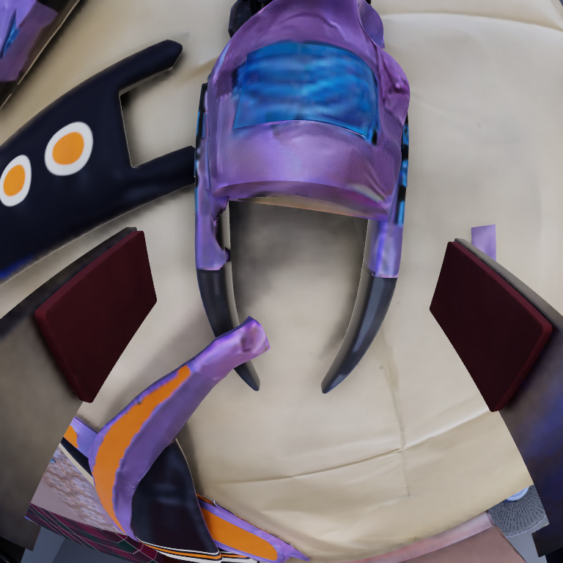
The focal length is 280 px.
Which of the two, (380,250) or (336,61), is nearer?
(336,61)

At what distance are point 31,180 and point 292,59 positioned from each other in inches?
4.36

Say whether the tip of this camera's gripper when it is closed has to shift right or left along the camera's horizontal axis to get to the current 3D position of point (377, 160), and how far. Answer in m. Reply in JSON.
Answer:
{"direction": "right", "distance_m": 0.019}

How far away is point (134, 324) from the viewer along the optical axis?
68 mm

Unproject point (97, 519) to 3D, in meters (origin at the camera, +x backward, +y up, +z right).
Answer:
(-0.220, -0.311, -0.241)

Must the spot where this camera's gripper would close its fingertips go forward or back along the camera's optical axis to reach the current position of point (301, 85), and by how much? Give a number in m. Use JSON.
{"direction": "back", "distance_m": 0.025}

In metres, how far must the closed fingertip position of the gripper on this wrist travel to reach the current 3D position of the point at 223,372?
0.039

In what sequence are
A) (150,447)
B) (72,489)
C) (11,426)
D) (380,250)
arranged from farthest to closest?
(72,489) → (150,447) → (380,250) → (11,426)

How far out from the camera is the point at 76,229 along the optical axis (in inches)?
3.79

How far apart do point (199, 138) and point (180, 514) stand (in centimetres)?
22.6

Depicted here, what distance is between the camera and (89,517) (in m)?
0.221

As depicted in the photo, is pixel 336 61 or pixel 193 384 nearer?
pixel 336 61

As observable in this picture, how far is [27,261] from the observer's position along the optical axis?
0.324 feet

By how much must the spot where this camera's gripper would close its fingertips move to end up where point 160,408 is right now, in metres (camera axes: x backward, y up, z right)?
(-0.018, -0.051, -0.050)

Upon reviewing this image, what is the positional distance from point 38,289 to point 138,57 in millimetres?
99

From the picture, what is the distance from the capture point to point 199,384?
87mm

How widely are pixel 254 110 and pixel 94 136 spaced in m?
0.073

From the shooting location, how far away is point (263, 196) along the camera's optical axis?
0.071 meters

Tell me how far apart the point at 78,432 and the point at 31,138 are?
184 mm

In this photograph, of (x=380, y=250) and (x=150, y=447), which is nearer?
(x=380, y=250)

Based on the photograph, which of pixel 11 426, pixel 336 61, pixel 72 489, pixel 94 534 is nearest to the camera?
pixel 11 426

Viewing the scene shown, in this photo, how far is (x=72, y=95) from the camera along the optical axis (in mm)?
79

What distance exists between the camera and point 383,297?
87mm

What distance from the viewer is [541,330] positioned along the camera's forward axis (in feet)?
0.113

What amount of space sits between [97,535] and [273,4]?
173.9cm

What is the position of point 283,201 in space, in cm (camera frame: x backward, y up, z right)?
(-7.6, 2.2, 0.1)

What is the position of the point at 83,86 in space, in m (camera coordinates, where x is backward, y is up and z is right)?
(-0.079, 0.082, -0.083)
